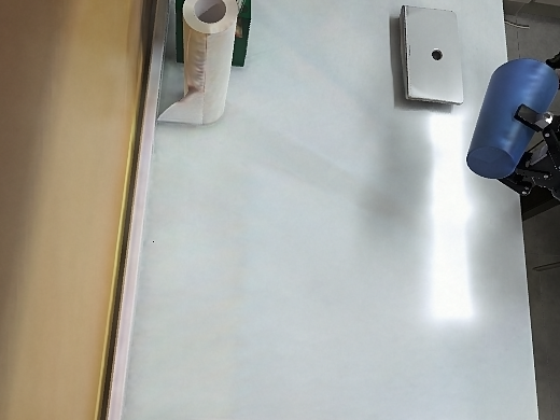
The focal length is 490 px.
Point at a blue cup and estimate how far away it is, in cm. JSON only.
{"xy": [507, 93], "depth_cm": 63.0}
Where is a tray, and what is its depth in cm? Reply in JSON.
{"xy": [406, 66], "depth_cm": 80.2}
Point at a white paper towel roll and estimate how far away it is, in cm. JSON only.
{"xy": [203, 106], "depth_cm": 69.7}
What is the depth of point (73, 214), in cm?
40.7
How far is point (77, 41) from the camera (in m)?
0.372
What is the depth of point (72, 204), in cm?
40.1
